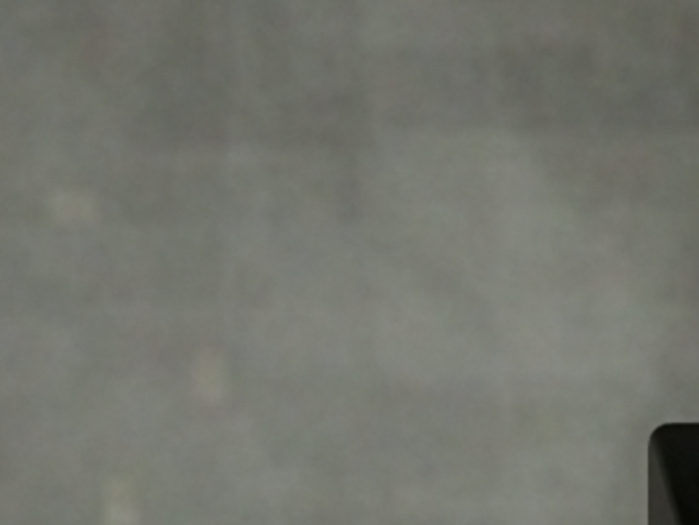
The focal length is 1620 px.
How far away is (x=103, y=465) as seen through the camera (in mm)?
224

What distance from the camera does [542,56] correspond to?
0.667ft

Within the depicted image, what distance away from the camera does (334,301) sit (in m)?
0.215

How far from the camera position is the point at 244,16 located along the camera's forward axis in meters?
0.204

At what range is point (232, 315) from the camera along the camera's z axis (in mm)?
216

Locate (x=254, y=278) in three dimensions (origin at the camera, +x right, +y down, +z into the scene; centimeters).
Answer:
(-1.3, 0.2, 21.4)

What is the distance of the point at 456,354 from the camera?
0.216 meters

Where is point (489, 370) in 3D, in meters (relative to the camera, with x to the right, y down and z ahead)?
(0.019, 0.014, 0.216)

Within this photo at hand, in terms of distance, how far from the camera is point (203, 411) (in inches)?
8.68

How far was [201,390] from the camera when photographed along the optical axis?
0.720 ft

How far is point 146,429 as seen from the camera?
22.2cm
